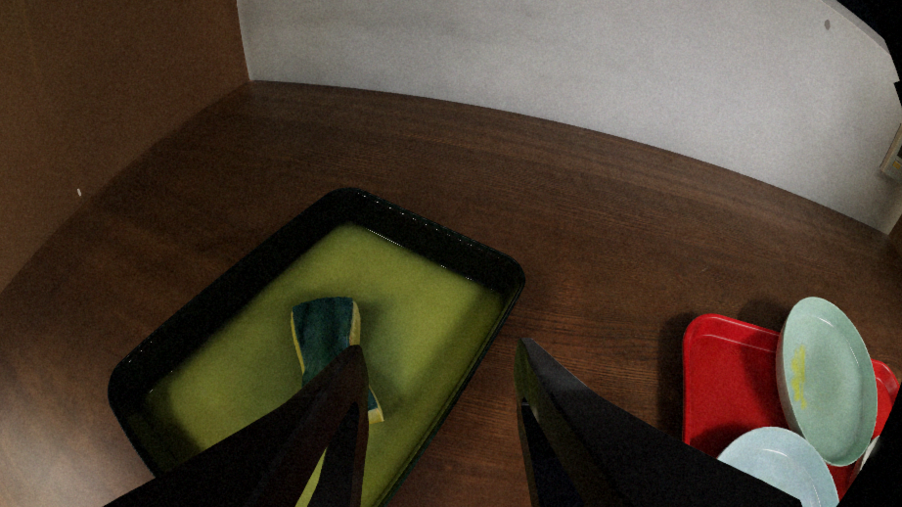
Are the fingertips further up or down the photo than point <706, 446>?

Up

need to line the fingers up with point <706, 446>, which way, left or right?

Right

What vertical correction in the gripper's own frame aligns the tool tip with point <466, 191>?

2.3 inches down

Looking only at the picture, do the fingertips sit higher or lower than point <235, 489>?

Higher

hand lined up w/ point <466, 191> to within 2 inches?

No

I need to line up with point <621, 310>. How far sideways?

6.5 inches to the right

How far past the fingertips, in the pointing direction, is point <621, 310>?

6.7 inches

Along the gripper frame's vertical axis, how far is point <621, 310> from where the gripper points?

4.6 inches down

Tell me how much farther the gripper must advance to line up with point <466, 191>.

12.6 inches

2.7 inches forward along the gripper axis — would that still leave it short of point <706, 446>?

No

